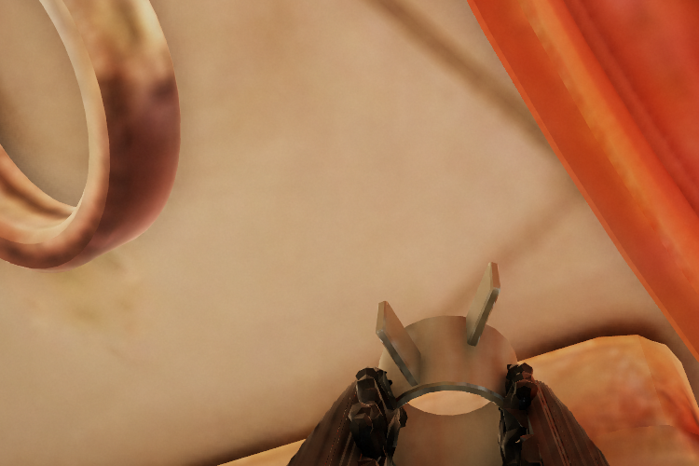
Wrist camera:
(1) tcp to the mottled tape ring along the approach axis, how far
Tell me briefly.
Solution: Still 5.4 centimeters.
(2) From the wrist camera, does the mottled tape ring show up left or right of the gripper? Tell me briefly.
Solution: That's left.
